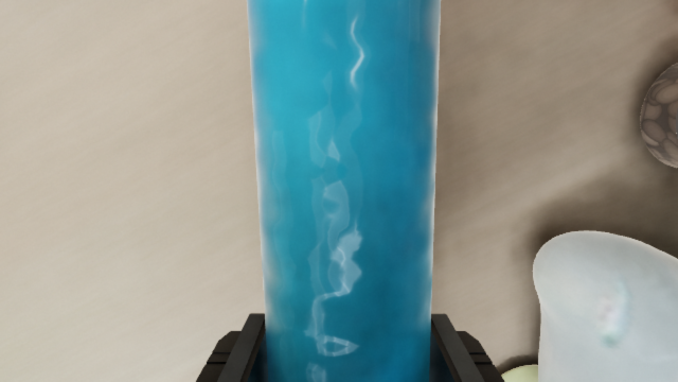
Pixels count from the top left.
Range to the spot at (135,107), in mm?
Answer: 169 mm
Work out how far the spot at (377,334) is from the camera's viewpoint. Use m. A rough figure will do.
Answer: 0.08 m
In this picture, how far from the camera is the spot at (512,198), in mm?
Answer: 177 mm
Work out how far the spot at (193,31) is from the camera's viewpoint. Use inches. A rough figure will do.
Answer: 6 in
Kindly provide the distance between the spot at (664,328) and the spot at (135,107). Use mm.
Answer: 225 mm
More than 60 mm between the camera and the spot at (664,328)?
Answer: yes
